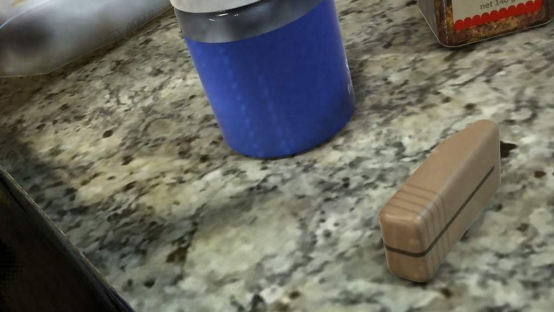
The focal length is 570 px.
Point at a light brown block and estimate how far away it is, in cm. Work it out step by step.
Pixel: (431, 190)
Edge pixels: (388, 266), (496, 123)
Apparent size = √((496 − 388)² + (266 − 123)²) = 179 px
Actual size ≈ 5.8 cm
Distance = focal length × actual size ÷ apparent size = 570 × 5.8 ÷ 179 = 18.5 cm
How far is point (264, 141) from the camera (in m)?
0.246
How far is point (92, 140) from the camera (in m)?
0.310
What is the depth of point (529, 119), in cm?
22.7
